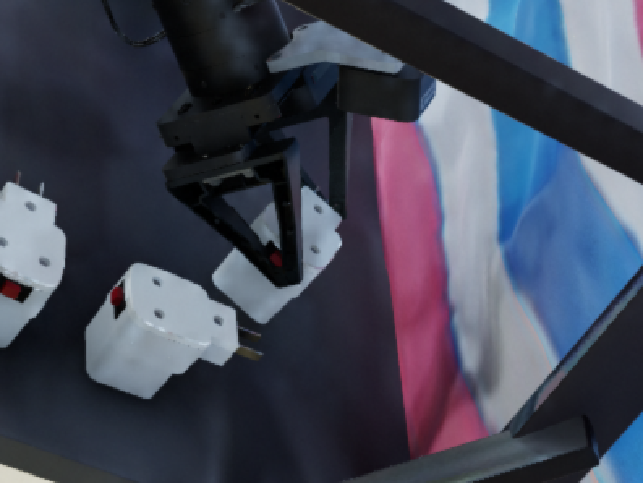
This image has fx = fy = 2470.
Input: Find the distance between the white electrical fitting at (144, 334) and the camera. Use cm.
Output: 116.2 cm
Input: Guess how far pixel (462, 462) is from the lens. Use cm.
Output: 112.2 cm
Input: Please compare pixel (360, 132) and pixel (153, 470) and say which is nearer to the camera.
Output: Pixel (153, 470)
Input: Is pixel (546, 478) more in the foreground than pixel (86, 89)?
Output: Yes
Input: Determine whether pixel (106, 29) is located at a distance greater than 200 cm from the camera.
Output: No
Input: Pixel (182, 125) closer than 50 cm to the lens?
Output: No
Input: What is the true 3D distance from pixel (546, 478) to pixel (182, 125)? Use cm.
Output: 25.6 cm
